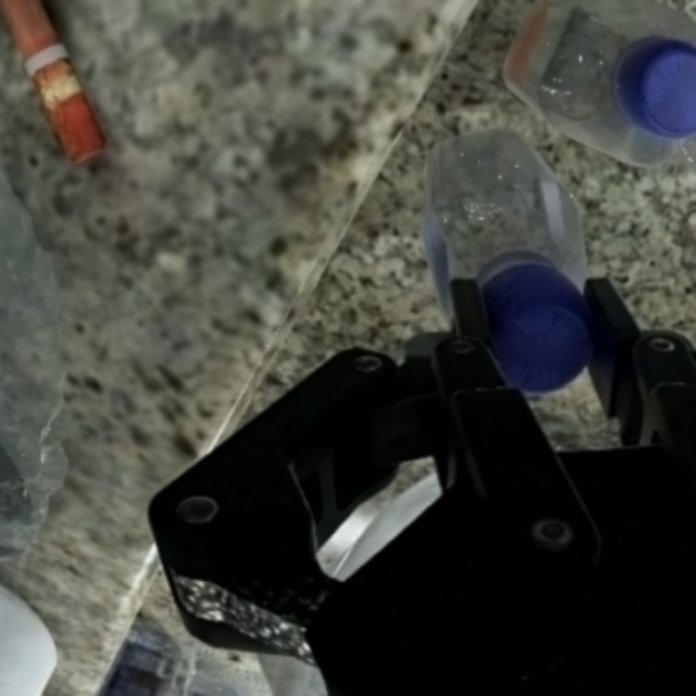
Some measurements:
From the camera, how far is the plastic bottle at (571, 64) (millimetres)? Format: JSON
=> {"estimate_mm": 197}
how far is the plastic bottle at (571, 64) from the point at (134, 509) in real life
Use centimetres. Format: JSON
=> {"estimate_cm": 31.5}
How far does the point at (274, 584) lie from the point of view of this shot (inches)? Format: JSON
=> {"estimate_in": 3.4}
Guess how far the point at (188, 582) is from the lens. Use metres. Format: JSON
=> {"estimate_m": 0.088}
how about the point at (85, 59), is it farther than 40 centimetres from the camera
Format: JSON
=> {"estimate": false}
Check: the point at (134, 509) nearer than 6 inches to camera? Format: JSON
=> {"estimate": false}
